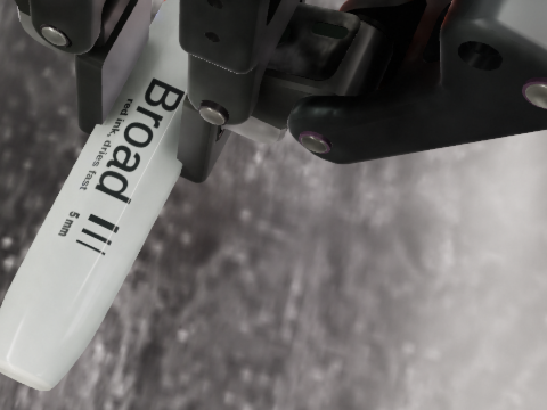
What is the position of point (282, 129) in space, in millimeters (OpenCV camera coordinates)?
(2, -14, 187)

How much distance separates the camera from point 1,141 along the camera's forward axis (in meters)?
0.294

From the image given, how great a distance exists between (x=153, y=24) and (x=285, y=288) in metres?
0.099

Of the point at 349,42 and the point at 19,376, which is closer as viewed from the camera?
the point at 349,42

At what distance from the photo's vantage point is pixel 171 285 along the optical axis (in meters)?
0.288

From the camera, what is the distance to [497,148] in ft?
1.038

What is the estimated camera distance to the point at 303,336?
288 mm

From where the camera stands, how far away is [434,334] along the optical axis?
0.964ft

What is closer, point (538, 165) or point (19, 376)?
point (19, 376)

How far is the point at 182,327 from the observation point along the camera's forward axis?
284 millimetres

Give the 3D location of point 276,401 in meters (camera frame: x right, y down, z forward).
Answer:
(0.001, 0.053, 0.281)

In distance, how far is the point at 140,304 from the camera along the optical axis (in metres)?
0.285

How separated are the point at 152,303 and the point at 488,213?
103mm

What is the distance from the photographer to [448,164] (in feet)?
1.024

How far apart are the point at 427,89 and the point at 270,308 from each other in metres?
0.150

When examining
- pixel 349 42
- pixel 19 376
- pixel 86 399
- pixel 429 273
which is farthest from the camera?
pixel 429 273

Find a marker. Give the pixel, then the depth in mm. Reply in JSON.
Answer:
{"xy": [139, 165], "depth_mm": 206}
